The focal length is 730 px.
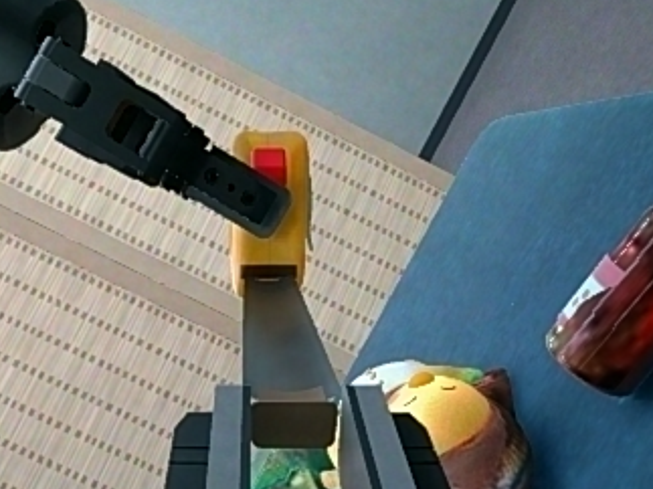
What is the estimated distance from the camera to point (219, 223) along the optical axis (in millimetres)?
1350

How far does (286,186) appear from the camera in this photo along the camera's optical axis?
0.29 meters

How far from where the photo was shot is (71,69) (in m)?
0.25

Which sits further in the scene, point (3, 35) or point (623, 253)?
point (623, 253)

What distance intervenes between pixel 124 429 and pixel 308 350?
1.12 meters

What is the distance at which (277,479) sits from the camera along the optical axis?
2.951 ft

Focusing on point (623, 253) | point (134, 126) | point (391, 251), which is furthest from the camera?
point (391, 251)

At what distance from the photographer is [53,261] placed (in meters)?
1.25

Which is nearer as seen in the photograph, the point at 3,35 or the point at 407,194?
the point at 3,35

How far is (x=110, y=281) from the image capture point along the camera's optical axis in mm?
1273

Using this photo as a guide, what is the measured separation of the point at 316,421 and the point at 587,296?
36.0 cm

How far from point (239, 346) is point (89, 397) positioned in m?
0.28

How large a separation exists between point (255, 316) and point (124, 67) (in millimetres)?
1244

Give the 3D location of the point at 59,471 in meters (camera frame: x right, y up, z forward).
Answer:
(-0.443, -0.378, 1.162)

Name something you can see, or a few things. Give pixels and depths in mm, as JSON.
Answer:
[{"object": "dark red bottle", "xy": [613, 324], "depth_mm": 446}]

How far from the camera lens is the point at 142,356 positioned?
1.26 meters

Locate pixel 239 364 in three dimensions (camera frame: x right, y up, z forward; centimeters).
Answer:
(-15.8, -21.7, 130.4)

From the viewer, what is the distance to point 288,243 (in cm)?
29.0
